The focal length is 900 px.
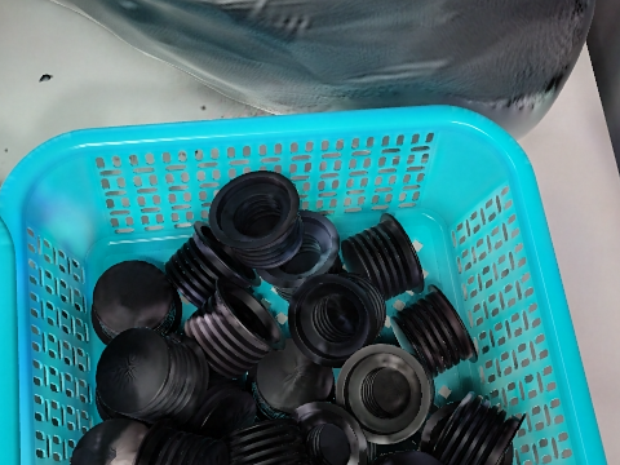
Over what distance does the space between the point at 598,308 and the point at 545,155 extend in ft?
0.263

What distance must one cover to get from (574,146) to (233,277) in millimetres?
191

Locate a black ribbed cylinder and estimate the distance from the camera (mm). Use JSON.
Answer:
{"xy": [315, 326], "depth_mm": 365}

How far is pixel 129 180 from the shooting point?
1.205 ft

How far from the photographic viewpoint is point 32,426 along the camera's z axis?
312 millimetres

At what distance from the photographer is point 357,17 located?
337 mm

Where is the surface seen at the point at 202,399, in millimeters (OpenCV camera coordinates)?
(-40, 62, 335)

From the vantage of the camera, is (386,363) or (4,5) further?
(4,5)

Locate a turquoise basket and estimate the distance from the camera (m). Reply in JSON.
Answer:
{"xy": [34, 196], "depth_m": 0.345}

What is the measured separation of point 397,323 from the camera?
1.213 ft

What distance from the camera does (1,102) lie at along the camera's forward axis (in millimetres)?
424

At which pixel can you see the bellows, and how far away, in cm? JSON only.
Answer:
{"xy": [240, 315], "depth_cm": 37.1}

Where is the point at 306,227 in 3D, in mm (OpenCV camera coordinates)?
(-1, -2, 387)

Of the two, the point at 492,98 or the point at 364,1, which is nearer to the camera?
the point at 364,1

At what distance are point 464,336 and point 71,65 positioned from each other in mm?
227

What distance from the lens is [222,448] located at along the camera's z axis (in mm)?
318

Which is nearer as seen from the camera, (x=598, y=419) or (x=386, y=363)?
(x=386, y=363)

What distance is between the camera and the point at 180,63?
39.5cm

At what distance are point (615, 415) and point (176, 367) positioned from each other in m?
0.199

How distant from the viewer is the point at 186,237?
1.324 ft
